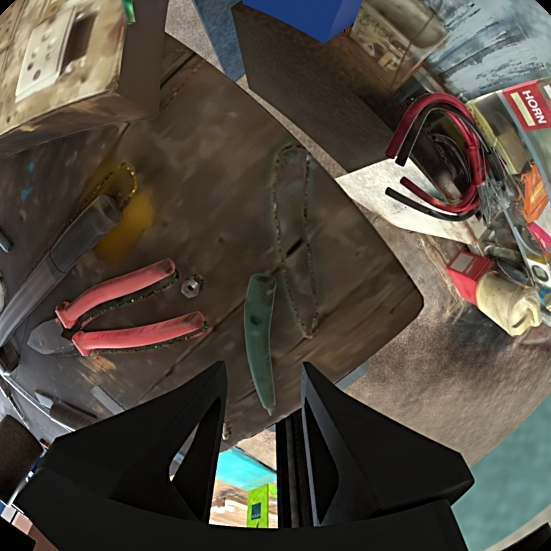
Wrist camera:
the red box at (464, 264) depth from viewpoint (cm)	78.2
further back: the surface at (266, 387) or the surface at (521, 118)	surface at (521, 118)
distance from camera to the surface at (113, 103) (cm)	9.0
